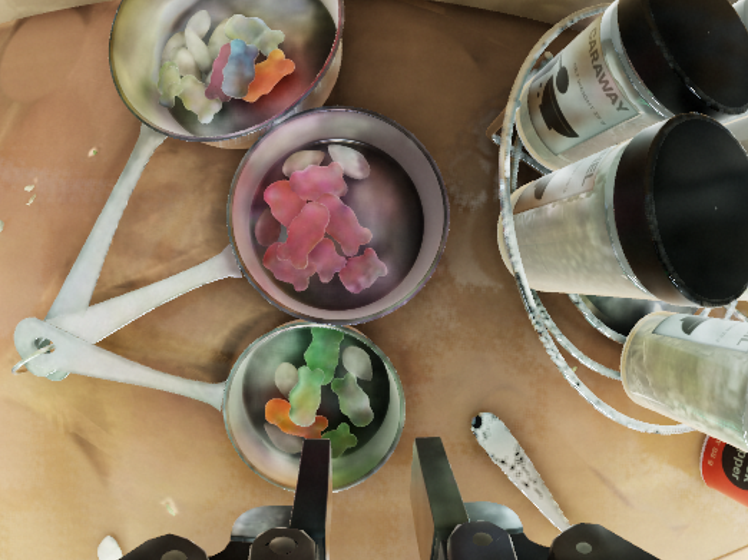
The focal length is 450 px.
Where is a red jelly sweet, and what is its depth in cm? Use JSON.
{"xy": [305, 186], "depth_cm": 16.6}
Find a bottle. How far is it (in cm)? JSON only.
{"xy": [668, 357], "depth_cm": 13.7}
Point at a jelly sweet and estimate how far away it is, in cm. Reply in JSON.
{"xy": [264, 37], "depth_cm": 15.8}
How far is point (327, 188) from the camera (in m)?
0.17
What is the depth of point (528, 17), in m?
0.17
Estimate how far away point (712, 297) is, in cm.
7.7
